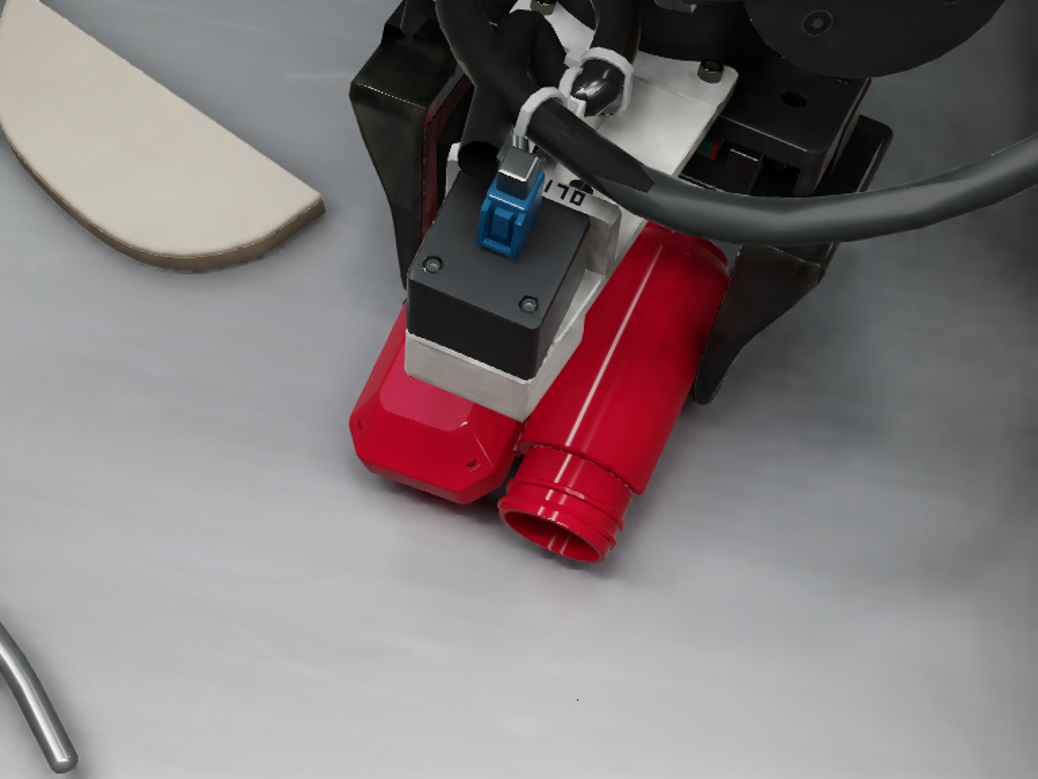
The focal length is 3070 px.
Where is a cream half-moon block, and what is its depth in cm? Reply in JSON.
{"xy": [57, 81], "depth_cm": 79.8}
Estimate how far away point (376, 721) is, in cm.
74.6
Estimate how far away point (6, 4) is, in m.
0.807
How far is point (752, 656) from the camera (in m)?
0.749
